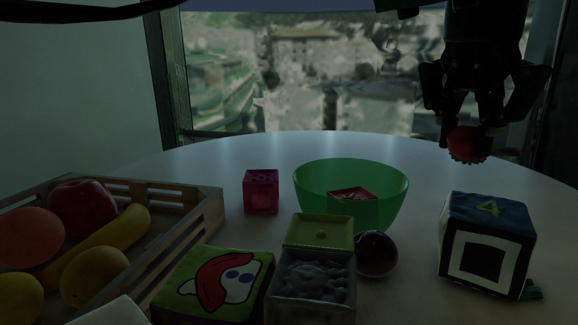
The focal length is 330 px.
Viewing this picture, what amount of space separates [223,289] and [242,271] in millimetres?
23

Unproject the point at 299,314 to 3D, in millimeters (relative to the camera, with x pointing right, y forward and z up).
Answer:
(6, 197, -91)

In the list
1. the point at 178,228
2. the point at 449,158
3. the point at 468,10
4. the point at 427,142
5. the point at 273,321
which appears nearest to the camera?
the point at 273,321

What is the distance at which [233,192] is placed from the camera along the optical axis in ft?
1.953

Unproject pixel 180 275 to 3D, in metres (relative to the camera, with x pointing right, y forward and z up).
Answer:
(-0.086, 0.261, -0.090)

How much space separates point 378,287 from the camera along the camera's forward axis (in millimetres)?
359

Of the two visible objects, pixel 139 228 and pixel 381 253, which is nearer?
pixel 381 253

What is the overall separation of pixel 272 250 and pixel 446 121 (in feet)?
0.882

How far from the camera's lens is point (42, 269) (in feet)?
1.270

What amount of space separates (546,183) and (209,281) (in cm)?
66.0

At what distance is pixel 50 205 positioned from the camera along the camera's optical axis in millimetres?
429

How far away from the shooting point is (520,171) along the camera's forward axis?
2.229ft

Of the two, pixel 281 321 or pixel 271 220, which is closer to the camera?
pixel 281 321

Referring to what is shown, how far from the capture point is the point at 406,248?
0.428 meters

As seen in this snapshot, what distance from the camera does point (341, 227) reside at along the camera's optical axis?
276 millimetres

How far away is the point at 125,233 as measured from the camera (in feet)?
1.335

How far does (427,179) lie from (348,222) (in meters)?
0.428
